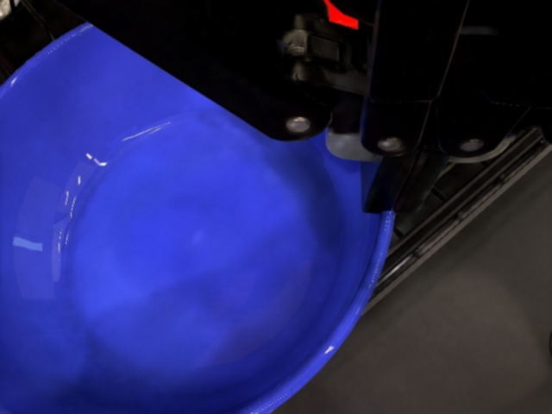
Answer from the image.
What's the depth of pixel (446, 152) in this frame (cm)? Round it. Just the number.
13

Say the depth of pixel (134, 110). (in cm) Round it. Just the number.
23

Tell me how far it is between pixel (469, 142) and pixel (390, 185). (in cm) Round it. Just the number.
3

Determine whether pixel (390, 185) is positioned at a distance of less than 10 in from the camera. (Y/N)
Y.

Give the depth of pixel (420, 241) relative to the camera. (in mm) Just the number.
265

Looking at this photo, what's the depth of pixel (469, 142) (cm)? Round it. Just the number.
12

